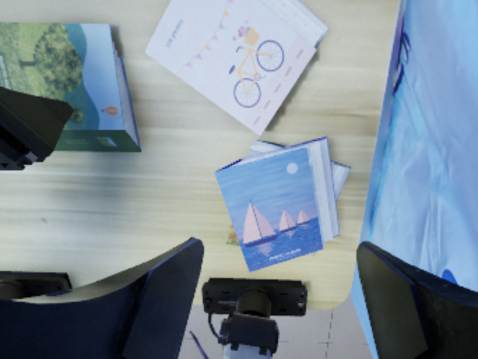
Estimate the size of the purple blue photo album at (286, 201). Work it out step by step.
Real size ≈ 17.3 cm
Opposite edges: (230, 220), (334, 187)
Apparent size = √((334 - 230)² + (220 - 187)²) = 109 px
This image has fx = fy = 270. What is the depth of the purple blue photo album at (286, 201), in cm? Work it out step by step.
Depth = focal length · real size / apparent size = 270 · 17.3 / 109 = 42.9 cm
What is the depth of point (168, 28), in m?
0.33
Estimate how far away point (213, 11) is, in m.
0.33
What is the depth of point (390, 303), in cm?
10.5
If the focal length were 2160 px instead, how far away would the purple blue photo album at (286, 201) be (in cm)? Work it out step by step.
Depth = focal length · real size / apparent size = 2160 · 17.3 / 109 = 342.8 cm
